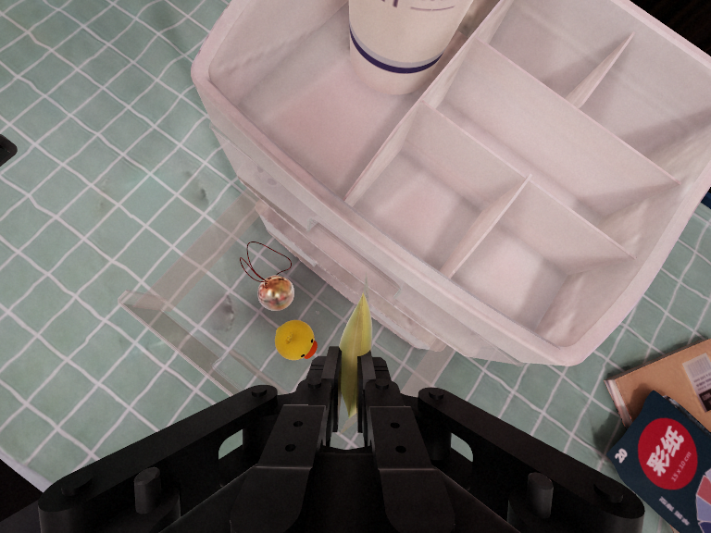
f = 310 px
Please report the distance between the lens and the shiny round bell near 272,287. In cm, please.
24.6
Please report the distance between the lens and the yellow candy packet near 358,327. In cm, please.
14.3
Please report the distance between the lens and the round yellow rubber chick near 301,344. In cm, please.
23.7
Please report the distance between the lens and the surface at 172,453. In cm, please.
7.7
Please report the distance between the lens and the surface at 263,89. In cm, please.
17.8
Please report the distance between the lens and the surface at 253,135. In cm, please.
14.1
